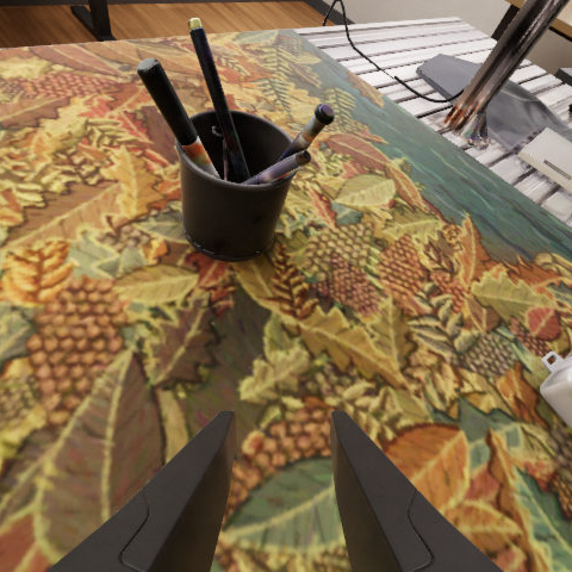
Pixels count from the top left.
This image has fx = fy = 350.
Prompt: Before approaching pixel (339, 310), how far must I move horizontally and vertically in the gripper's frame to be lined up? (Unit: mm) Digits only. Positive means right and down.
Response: 41, 34

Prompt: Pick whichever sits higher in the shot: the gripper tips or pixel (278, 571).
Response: the gripper tips

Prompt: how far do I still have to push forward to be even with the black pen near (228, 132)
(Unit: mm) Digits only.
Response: 188

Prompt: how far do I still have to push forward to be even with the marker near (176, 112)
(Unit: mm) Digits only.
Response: 141

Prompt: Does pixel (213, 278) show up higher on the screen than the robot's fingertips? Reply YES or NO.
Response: YES

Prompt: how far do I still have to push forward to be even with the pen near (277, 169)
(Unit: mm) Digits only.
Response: 142

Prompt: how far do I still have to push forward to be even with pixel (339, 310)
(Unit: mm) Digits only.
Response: 175

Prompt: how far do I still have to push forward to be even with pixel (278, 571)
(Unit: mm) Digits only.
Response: 40

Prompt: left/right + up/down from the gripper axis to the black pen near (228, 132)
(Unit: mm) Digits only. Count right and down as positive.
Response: -43, -98

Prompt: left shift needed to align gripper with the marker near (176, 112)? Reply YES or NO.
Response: YES

